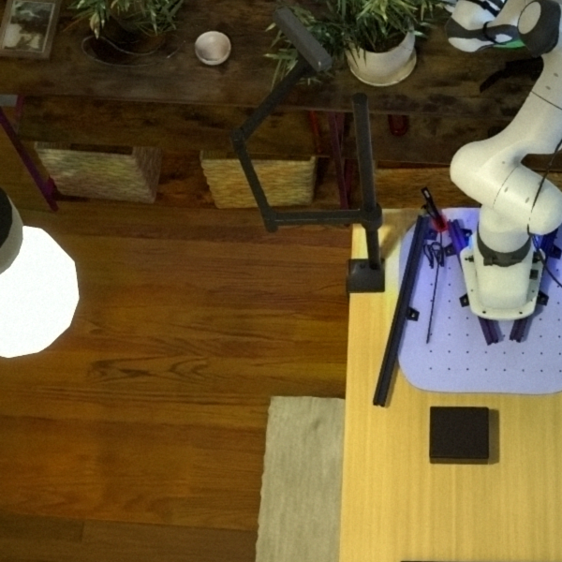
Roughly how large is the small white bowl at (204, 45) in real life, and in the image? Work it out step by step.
True size ≈ 9.4 cm
Edge pixels: (200, 60), (225, 35)
Apparent size = √((225 - 200)² + (60 - 35)²) = 35 px
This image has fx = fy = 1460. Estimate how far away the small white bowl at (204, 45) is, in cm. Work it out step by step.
Depth = focal length · true size / apparent size = 1460 · 9.4 / 35 = 392.1 cm
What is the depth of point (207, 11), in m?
3.760
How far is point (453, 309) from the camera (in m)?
3.238
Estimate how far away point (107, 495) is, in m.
4.056
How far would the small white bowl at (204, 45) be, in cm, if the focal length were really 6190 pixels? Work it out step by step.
Depth = focal length · true size / apparent size = 6190 · 9.4 / 35 = 1662.5 cm
